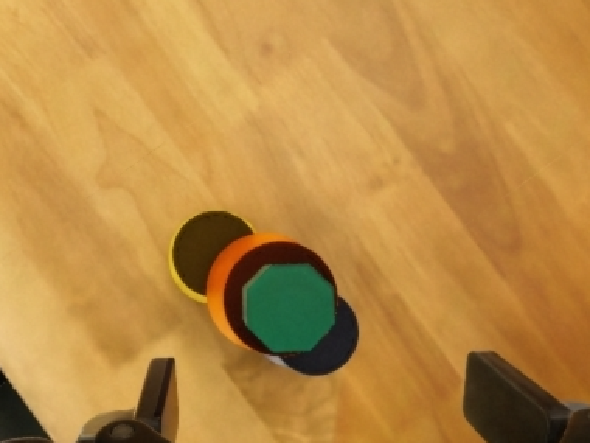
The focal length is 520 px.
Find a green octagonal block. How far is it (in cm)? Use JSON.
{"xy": [297, 296], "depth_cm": 22.1}
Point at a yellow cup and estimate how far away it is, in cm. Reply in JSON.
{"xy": [207, 233], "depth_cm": 34.3}
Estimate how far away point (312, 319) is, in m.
0.221
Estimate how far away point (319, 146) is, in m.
0.429
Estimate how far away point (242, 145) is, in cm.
42.8
